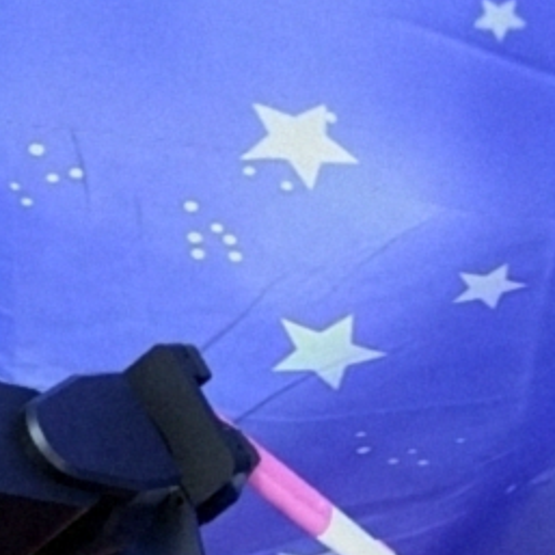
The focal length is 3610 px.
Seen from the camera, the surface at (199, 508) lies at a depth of 152 cm.
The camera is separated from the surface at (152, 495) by 147 cm.
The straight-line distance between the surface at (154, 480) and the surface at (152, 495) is 1 cm.
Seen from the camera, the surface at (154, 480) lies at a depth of 146 cm.
